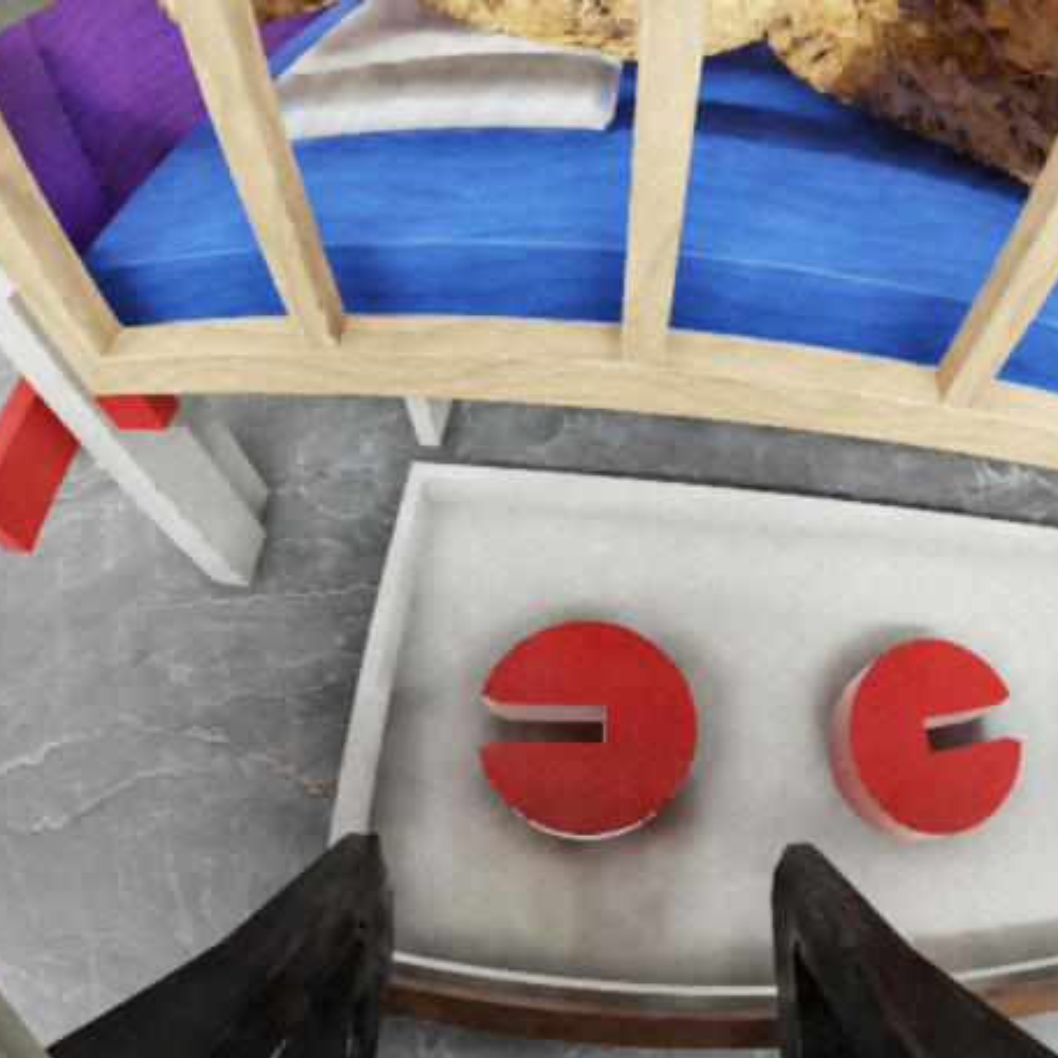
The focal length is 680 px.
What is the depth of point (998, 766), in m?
0.125
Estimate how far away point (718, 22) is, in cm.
8.9
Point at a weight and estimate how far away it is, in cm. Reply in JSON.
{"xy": [648, 738], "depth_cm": 12.9}
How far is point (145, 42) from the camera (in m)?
0.101
